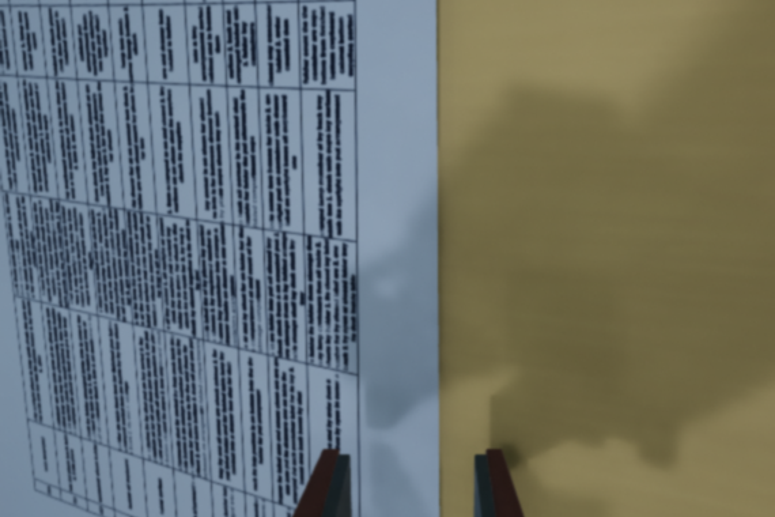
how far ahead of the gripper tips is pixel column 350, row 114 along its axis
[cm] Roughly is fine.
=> roughly 3 centimetres
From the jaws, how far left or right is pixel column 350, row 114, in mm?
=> left 18 millimetres
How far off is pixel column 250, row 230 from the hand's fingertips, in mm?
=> roughly 93 millimetres
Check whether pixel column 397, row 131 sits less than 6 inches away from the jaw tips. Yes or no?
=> yes
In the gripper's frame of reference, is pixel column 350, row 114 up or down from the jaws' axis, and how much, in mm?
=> up 95 millimetres
